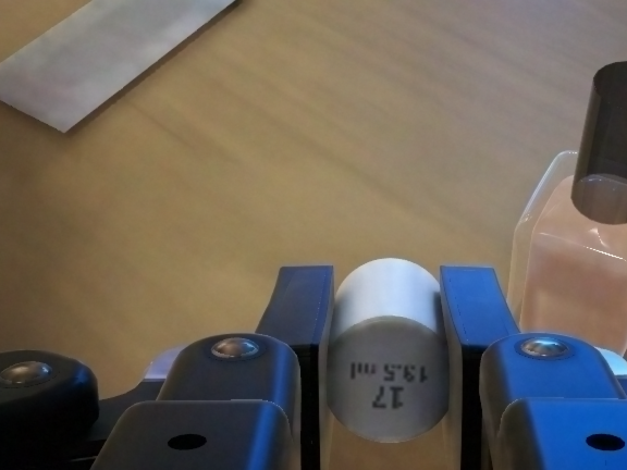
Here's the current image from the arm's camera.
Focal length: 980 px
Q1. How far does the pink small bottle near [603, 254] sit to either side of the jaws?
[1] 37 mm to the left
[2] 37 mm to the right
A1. 2

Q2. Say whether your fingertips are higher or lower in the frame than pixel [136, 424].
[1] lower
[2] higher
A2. 2

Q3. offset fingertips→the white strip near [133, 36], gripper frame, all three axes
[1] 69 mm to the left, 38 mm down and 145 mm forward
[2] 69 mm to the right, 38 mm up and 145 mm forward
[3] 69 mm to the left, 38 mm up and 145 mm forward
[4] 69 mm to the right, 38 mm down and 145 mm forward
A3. 3

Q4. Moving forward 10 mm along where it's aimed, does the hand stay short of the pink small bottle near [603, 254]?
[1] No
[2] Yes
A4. 2

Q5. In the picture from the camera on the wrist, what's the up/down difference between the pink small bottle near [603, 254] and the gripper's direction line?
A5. 5 mm up

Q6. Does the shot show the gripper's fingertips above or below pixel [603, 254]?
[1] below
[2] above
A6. 1

